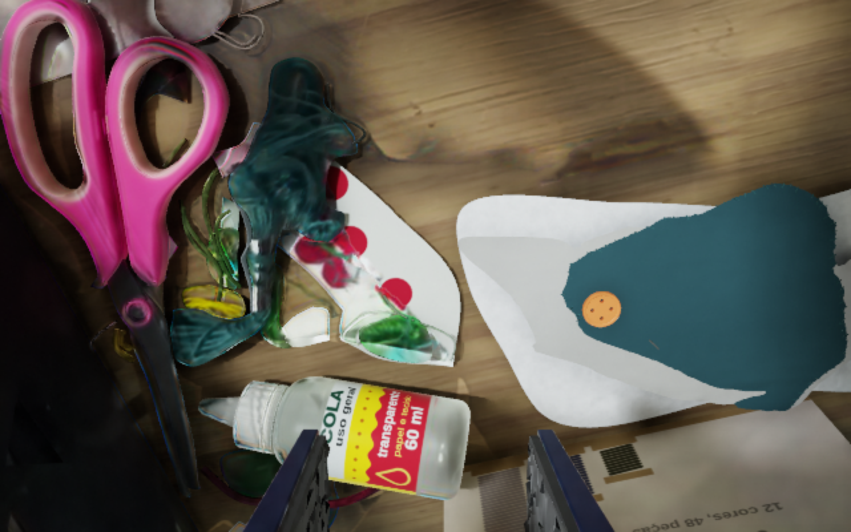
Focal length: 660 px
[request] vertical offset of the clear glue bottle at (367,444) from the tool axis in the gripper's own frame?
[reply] In the tool frame, the vertical correction needed to align with the clear glue bottle at (367,444) is 2.2cm down.
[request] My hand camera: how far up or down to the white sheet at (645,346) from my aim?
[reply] Target offset 0.9cm up.
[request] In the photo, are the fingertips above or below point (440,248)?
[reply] The fingertips appear below point (440,248) in the photo.
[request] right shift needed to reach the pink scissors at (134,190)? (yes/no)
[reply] no
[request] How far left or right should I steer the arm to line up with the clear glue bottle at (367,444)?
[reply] Just about 2.1cm to the left.
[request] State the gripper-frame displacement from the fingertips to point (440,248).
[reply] Head 0.5cm to the right, 4.5cm up and 9.7cm forward.
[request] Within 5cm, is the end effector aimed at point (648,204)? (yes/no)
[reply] no
